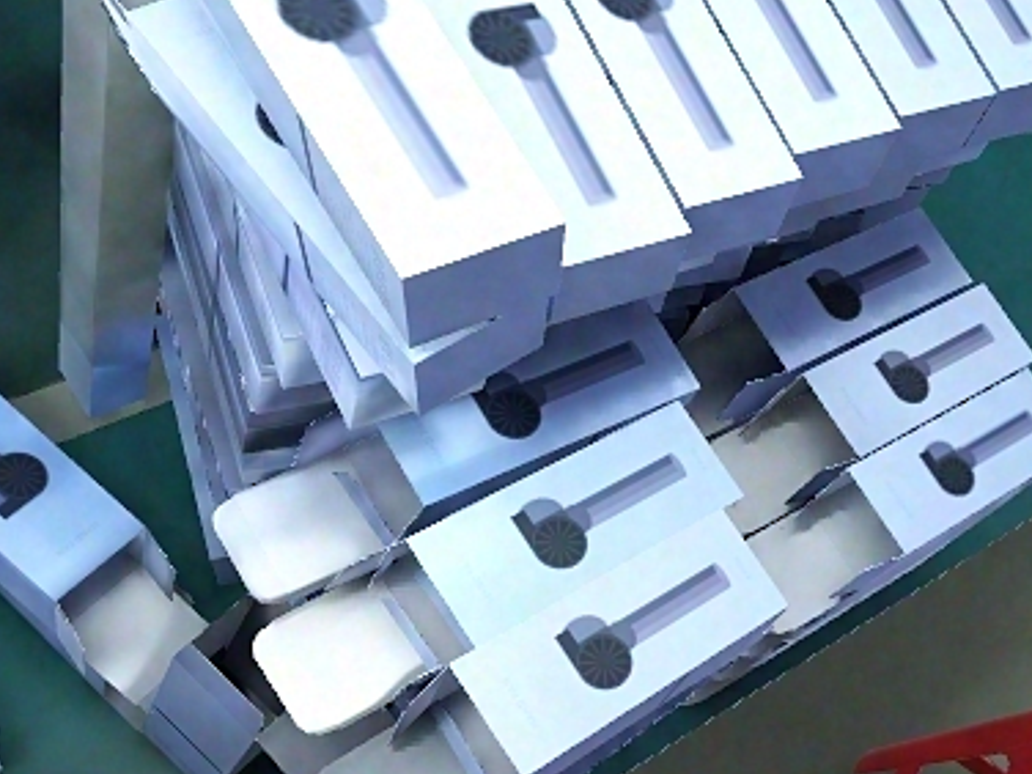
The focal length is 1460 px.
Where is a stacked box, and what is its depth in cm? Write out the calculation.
Pixel: (951, 476)
Edges: (874, 453), (930, 542)
Span in the image = sqrt((930 - 874)^2 + (542 - 453)^2) = 105 px
True span ≈ 6.9 cm
Distance from the camera = focal length * true span / span in the image = 1460 * 6.9 / 105 = 95.9 cm
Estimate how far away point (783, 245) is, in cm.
104.2
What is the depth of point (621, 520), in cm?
78.5
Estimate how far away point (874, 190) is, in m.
0.820
